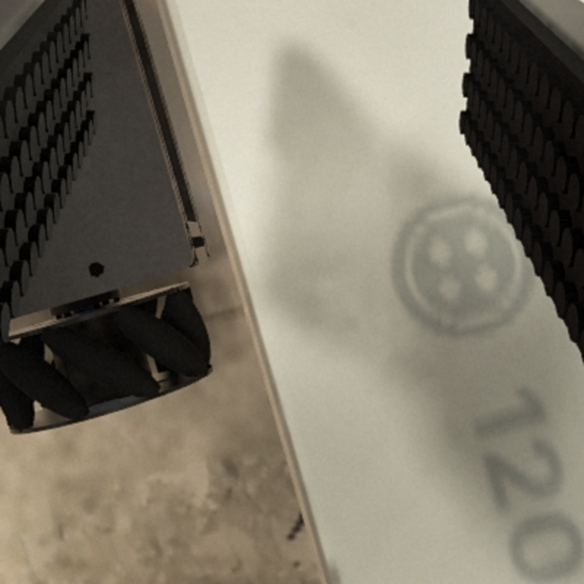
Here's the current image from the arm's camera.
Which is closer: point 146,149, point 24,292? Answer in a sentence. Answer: In this photo, of point 146,149 and point 24,292, the one closer to the camera is point 24,292.
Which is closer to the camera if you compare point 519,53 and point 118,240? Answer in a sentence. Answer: Looking at point 519,53 and point 118,240, the camera sits closer to point 519,53.
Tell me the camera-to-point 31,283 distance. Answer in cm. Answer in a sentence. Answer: Point 31,283 appears at a camera distance of 66.1 cm.
